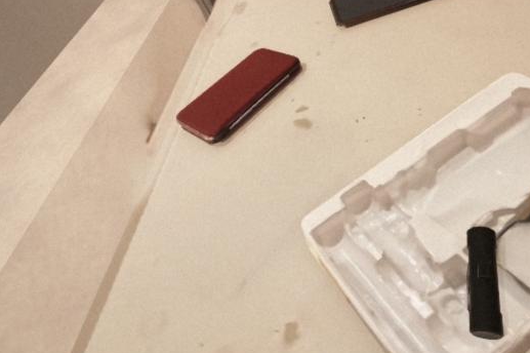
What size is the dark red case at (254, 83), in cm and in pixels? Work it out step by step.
Physical size ≈ 15.6 cm
Edges: (192, 135), (289, 54)
Apparent size = √((289 − 192)² + (135 − 54)²) = 126 px
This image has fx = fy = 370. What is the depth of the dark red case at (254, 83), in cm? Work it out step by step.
Depth = focal length × physical size ÷ apparent size = 370 × 15.6 ÷ 126 = 45.8 cm
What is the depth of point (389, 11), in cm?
49.2
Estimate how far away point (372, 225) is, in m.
0.295
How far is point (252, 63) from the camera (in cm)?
47.7
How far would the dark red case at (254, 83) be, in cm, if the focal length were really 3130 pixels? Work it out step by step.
Depth = focal length × physical size ÷ apparent size = 3130 × 15.6 ÷ 126 = 387.5 cm
